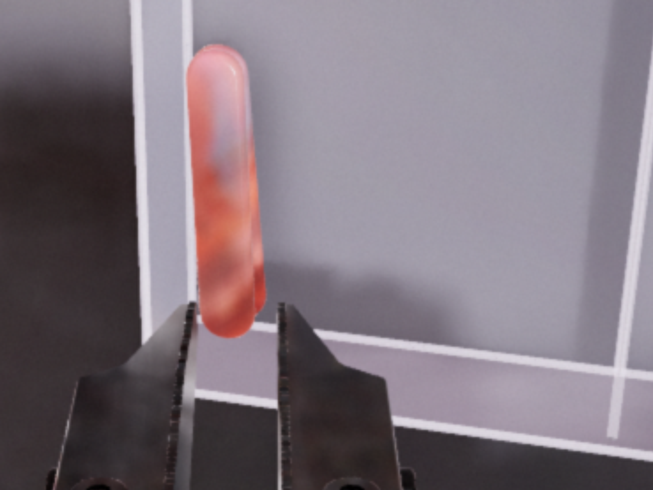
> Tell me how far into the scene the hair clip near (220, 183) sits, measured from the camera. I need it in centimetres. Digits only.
22.4
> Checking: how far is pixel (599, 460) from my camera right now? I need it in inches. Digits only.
9.5
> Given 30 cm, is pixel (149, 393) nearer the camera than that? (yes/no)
yes
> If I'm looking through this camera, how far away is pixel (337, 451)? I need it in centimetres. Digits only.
17.0
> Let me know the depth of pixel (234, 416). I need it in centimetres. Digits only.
25.2
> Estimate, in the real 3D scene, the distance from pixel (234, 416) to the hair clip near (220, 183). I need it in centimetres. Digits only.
4.7
